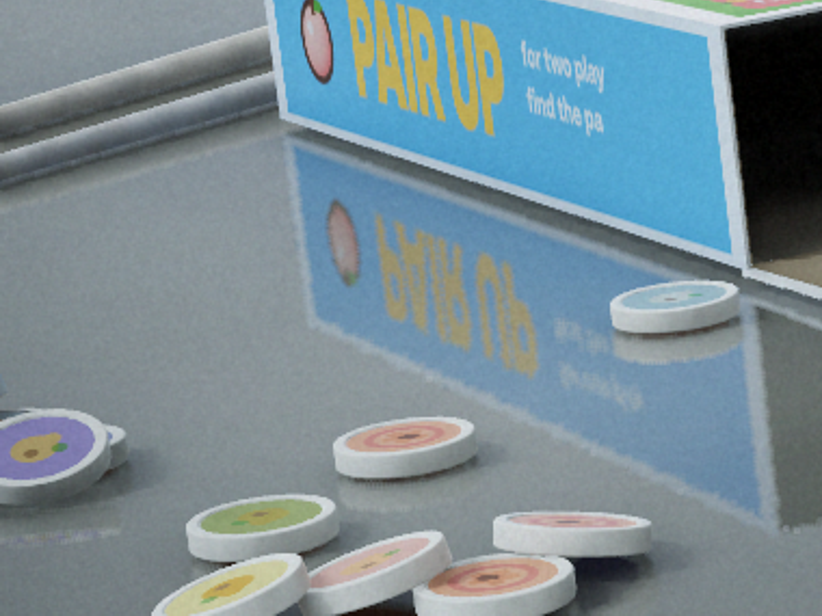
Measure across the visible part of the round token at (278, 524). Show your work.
True span ~ 1.7 cm
Opposite edges: (188, 539), (337, 515)
Span in pixels = sqrt((337 - 188)**2 + (539 - 515)**2) = 151 px
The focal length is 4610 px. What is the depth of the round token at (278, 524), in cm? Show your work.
Distance = focal length * true span / span in pixels = 4610 * 1.7 / 151 = 51.9 cm
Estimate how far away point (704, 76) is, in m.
0.63
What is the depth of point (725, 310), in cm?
60.5
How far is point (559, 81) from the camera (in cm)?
67.5
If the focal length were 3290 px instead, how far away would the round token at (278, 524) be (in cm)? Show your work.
Distance = focal length * true span / span in pixels = 3290 * 1.7 / 151 = 37.0 cm
